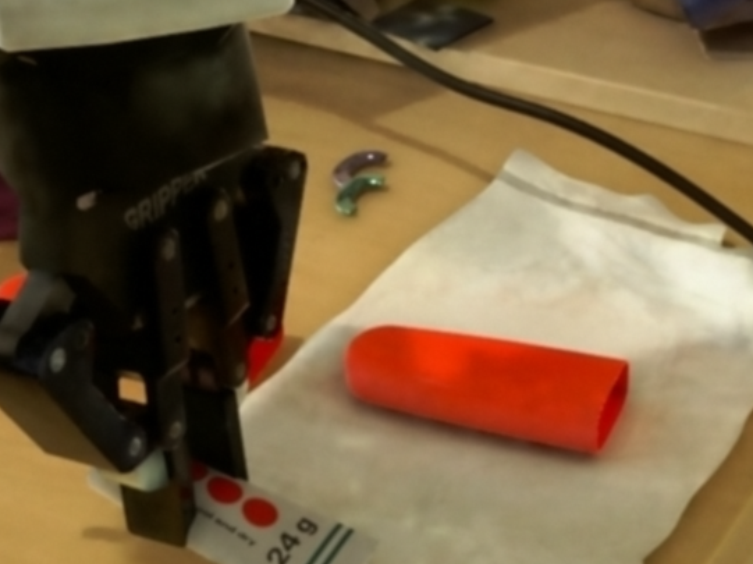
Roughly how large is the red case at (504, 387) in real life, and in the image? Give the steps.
True size ≈ 10.6 cm
Opposite edges: (345, 359), (621, 408)
Size in pixels = √((621 - 345)² + (408 - 359)²) = 280 px
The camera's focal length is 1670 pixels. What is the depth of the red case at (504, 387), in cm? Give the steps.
Distance = focal length · true size / size in pixels = 1670 · 10.6 / 280 = 63.2 cm
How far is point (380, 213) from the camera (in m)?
0.757
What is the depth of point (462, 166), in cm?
79.4
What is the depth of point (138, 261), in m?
0.448
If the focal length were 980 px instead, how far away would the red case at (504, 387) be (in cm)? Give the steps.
Distance = focal length · true size / size in pixels = 980 · 10.6 / 280 = 37.1 cm
